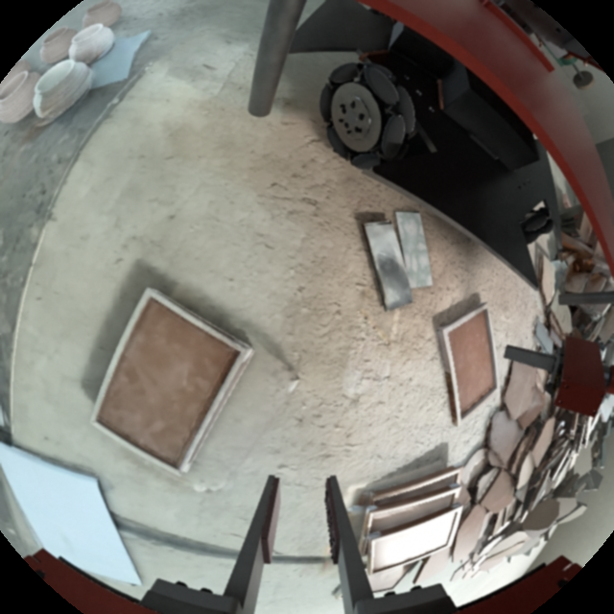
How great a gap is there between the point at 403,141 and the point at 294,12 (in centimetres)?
19.5

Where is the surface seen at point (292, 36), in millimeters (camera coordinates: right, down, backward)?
(-9, -162, -96)

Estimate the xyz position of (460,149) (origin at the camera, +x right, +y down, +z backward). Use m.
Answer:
(0.186, -0.191, -0.238)

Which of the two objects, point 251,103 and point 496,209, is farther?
point 496,209

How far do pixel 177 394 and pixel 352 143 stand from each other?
0.363m

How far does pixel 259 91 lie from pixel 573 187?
24.0 centimetres

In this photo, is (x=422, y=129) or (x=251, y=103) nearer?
(x=251, y=103)

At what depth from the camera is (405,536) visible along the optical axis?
31.1 centimetres

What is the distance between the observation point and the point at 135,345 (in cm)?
24.2

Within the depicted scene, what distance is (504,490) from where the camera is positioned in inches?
14.99

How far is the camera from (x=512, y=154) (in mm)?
243

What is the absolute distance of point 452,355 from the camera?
0.375 metres

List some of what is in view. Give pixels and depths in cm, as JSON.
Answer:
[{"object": "pale blue-white sheet", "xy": [77, 494], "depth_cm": 20.6}, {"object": "pale grey-green rectangular slab", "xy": [412, 235], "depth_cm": 36.2}, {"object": "cloudy grey rectangular slab", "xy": [383, 262], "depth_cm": 33.7}, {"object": "reddish-brown framed tile", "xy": [463, 378], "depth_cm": 38.4}]

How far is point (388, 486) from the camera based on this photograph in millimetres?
345

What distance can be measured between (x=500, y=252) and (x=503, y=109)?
199 millimetres

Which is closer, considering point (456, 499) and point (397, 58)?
point (397, 58)

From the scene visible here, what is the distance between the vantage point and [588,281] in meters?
0.466

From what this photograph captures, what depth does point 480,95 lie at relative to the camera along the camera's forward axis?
0.612ft
